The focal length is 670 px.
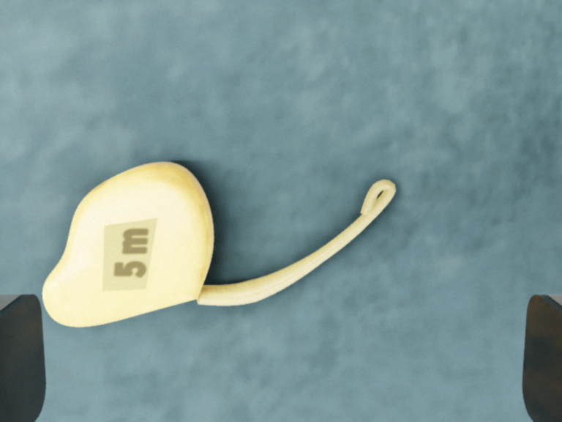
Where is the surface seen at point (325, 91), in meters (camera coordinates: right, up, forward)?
(0.023, 0.061, 0.345)

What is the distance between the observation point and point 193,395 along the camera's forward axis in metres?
0.372

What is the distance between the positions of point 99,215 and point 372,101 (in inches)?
5.83

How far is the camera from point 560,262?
0.361 m

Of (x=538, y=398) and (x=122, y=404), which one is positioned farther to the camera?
(x=122, y=404)

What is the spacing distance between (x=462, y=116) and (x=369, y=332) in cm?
12.6

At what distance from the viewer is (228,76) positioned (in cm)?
34.3

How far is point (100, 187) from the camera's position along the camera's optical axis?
1.057 feet

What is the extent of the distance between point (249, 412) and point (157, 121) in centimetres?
16.7

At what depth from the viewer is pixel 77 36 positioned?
34.0 cm

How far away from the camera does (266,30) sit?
13.38 inches

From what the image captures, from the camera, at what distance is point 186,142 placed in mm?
349

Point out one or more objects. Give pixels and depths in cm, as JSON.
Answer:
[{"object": "yellow tape measure", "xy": [114, 267], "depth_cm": 32.4}]

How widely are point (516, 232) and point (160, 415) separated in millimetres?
219

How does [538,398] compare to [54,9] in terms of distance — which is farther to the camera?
[54,9]

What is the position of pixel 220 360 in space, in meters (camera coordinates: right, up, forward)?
(-0.033, -0.082, 0.369)

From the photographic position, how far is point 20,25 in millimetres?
339
